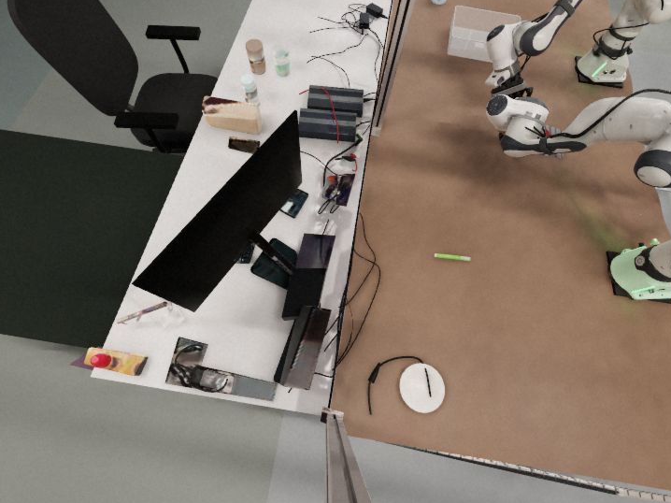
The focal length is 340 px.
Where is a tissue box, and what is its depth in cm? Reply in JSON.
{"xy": [249, 116], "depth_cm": 135.0}
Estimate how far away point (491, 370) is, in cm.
108.3
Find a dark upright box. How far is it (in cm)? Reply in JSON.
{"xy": [294, 361], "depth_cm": 93.4}
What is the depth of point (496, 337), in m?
1.126
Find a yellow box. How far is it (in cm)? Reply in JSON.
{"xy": [105, 361], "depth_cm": 100.4}
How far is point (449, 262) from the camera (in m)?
1.228
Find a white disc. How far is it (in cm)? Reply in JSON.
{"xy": [421, 398], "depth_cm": 103.9}
